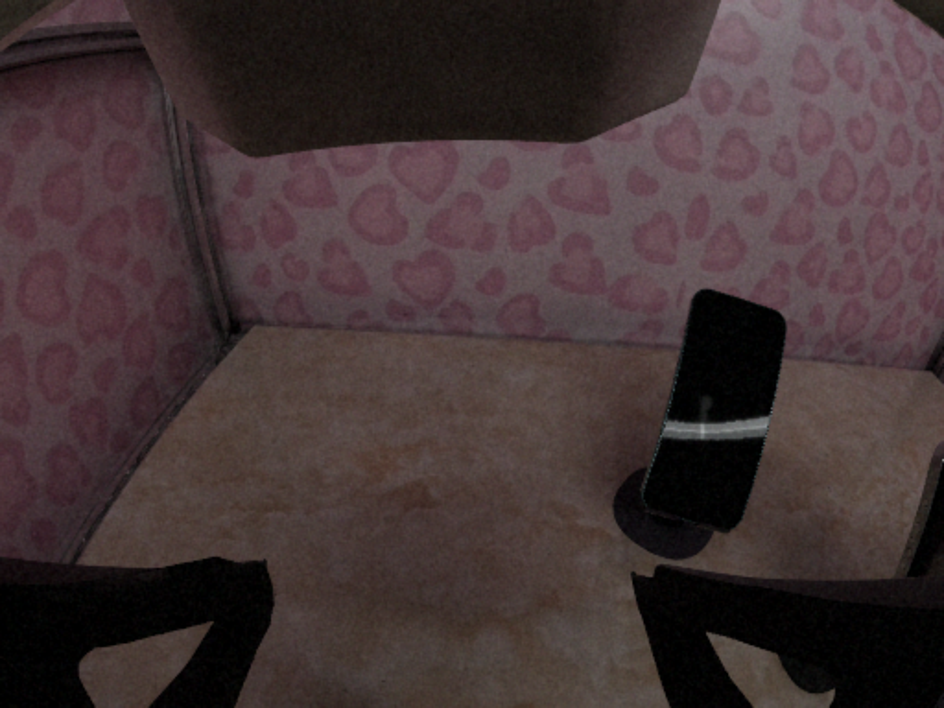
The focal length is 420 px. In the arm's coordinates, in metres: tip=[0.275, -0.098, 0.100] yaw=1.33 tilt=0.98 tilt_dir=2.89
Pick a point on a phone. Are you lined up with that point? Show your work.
Phone: at (718, 483)
Going straight down, the gripper lands at: (462, 698)
Gap right in the image ≈ 0.157 m
Gap up in the image ≈ 0.096 m
Image right, in the arm's axes = (cos(yaw), sin(yaw)) = (cos(1.33), sin(1.33)) = (0.238, 0.971)
Image up, in the arm's axes = (-sin(yaw), cos(yaw)) = (-0.971, 0.238)
Move = gap right × image right + gap up × image up = 0.157 × (0.238, 0.971) + 0.096 × (-0.971, 0.238) = (-0.056, 0.175) m
Target = tip + move = (0.275, -0.098) + (-0.056, 0.175) = (0.219, 0.077) m
Length of the move = √((-0.056)² + 0.175²) = 0.184 m
Lined up (within 0.02 m)? 0.184 ≥ 0.02, so no
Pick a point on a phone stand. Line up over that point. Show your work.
Phone stand: at (686, 535)
Going straight down, the gripper lands at: (462, 698)
Gap right in the image ≈ 0.163 m
Gap up in the image ≈ 0.100 m
Image right, in the arm's axes = (cos(yaw), sin(yaw)) = (cos(1.33), sin(1.33)) = (0.238, 0.971)
Image up, in the arm's axes = (-sin(yaw), cos(yaw)) = (-0.971, 0.238)
Move = gap right × image right + gap up × image up = 0.163 × (0.238, 0.971) + 0.100 × (-0.971, 0.238) = (-0.058, 0.182) m
Target = tip + move = (0.275, -0.098) + (-0.058, 0.182) = (0.217, 0.084) m
Length of the move = √((-0.058)² + 0.182²) = 0.191 m
Lined up to begin with (within 0.02 m)? 0.191 ≥ 0.02, so no
